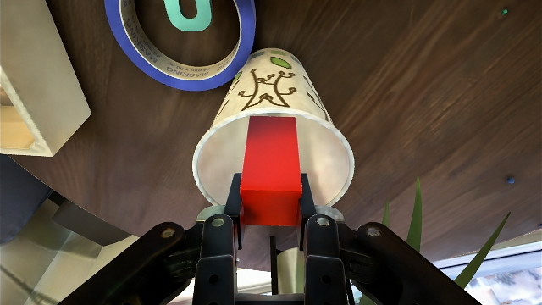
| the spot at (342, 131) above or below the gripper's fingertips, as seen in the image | above |
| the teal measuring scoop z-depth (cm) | 13 |
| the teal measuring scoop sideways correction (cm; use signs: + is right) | -3 |
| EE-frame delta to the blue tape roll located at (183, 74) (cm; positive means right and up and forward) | -7, +5, +9 |
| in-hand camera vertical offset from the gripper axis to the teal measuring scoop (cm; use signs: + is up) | +9 |
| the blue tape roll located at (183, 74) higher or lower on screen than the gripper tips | higher |
